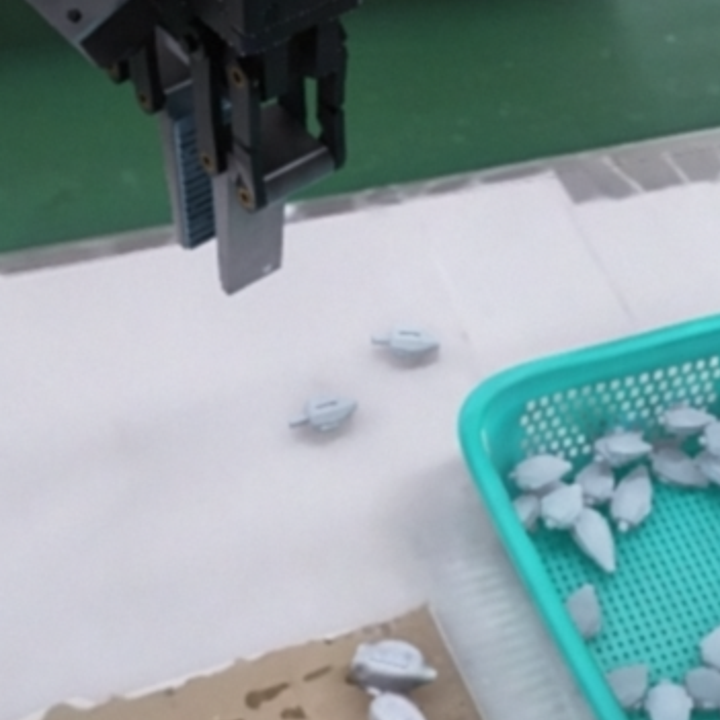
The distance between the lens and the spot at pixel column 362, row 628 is 17.6 inches.
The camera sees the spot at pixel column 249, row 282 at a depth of 17.5 inches.
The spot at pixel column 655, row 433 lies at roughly 19.7 inches from the camera.
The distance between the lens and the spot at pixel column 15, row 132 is 24.1 inches.
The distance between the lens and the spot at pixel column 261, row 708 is 16.8 inches.
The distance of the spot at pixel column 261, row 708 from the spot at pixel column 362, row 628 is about 1.8 inches.
